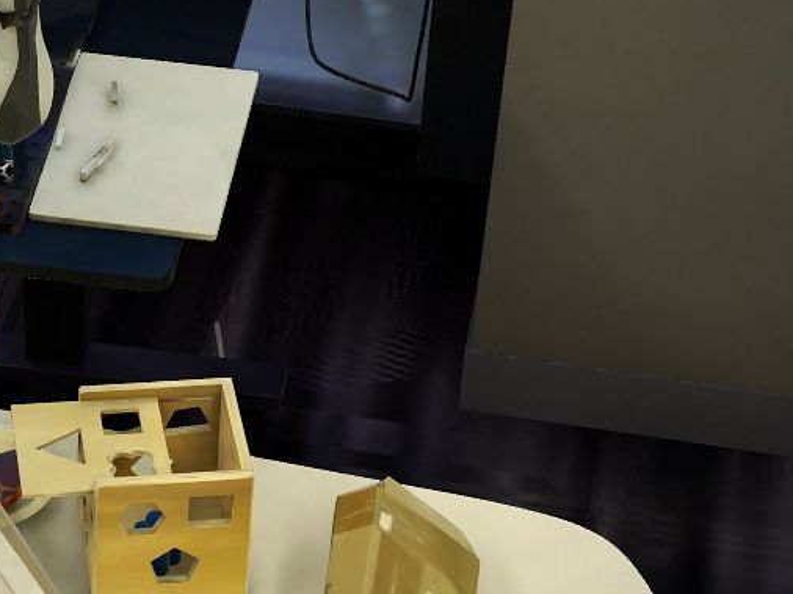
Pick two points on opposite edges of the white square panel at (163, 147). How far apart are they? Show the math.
Real size ≈ 18.6 cm
Opposite edges: (53, 135), (237, 156)
Size in the image = √((237 − 53)² + (156 − 135)²) = 185 px
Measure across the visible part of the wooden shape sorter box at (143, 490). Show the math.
Real size ≈ 20.2 cm
Opposite edges: (22, 498), (253, 484)
Size in the image = √((253 − 22)² + (498 − 484)²) = 231 px
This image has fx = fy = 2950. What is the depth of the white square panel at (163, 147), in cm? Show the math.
Distance = focal length × real size / size in the image = 2950 × 18.6 / 185 = 296.6 cm
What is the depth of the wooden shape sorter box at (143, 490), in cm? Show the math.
Distance = focal length × real size / size in the image = 2950 × 20.2 / 231 = 258.0 cm
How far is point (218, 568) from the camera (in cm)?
262.9
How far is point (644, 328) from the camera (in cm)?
395.4
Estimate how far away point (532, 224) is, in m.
3.888
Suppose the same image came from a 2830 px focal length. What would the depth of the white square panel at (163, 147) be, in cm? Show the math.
Distance = focal length × real size / size in the image = 2830 × 18.6 / 185 = 284.5 cm
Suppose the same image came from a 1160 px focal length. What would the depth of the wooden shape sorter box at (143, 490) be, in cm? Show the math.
Distance = focal length × real size / size in the image = 1160 × 20.2 / 231 = 101.4 cm
